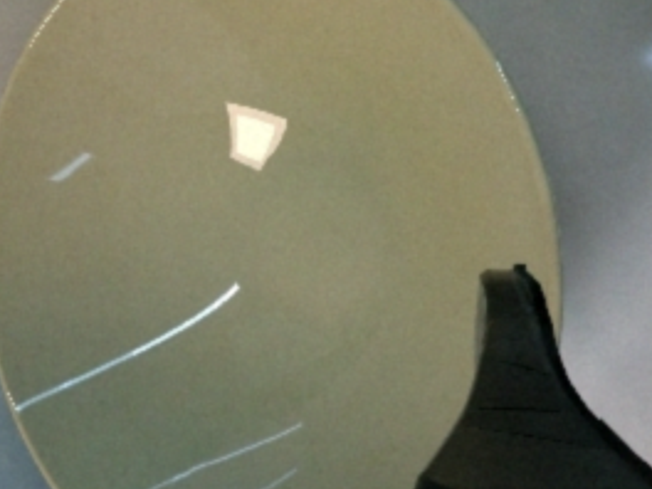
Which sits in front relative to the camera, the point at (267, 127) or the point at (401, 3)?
The nearer one is the point at (401, 3).

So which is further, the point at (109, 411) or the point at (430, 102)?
The point at (109, 411) is deeper.

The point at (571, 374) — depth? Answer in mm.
Estimated at 224 millimetres.

